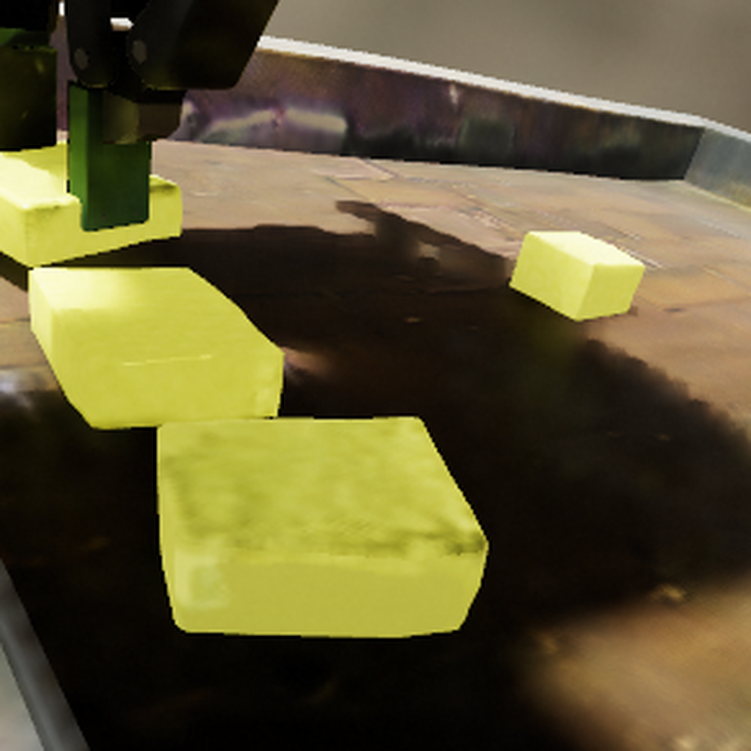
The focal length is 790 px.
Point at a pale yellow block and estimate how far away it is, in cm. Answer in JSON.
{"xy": [549, 261], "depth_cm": 28.8}
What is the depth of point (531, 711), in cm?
12.7
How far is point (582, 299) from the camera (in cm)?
28.2
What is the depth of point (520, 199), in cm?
43.9
